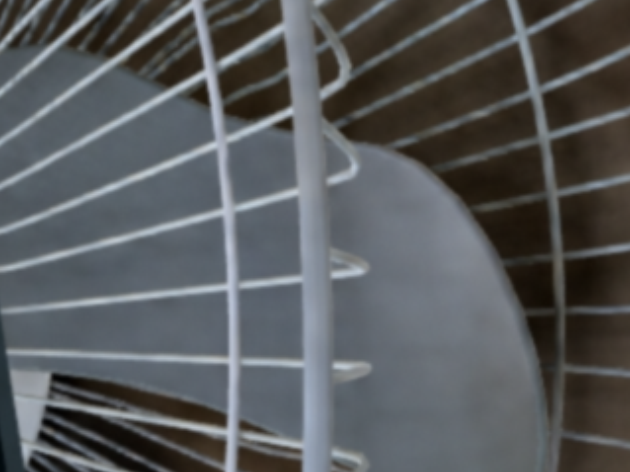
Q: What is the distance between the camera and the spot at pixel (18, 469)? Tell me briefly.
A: Measured from the camera, the spot at pixel (18, 469) is 0.08 meters away.
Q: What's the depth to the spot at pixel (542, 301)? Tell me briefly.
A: Looking through the camera, the spot at pixel (542, 301) is about 0.21 meters away.
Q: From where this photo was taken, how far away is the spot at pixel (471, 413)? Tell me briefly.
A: The spot at pixel (471, 413) lies at roughly 0.17 meters from the camera.
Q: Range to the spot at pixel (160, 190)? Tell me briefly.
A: The depth of the spot at pixel (160, 190) is 0.20 meters.
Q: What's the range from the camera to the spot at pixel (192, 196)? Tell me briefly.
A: The camera sees the spot at pixel (192, 196) at a depth of 0.20 meters.
